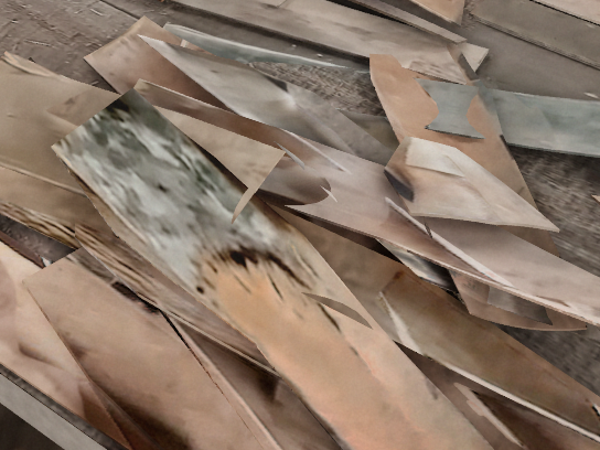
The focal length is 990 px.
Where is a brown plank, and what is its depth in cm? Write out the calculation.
Pixel: (424, 302)
Endpoints: (465, 377), (498, 328)
Span in pixels = √((498 - 465)² + (377 - 328)²) = 59 px
Physical span ≈ 4.2 cm
Distance from the camera = focal length × physical span / span in pixels = 990 × 4.2 / 59 = 70.5 cm
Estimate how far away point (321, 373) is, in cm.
67.0
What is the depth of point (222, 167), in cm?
72.4
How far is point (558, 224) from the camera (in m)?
0.801
